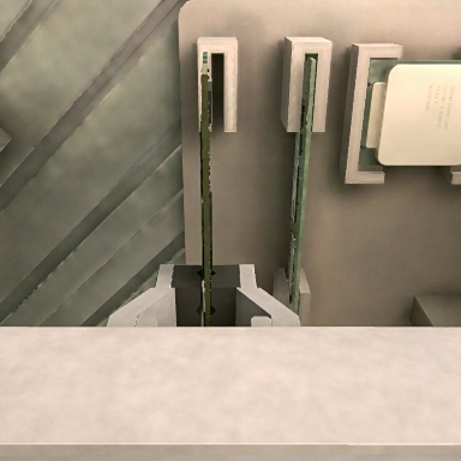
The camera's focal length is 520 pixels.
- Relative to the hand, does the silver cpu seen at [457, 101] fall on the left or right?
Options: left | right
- right
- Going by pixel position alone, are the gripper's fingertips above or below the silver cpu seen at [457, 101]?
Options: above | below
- below
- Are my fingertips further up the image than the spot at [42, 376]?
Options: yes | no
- yes
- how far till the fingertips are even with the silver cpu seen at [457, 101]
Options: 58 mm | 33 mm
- 58 mm
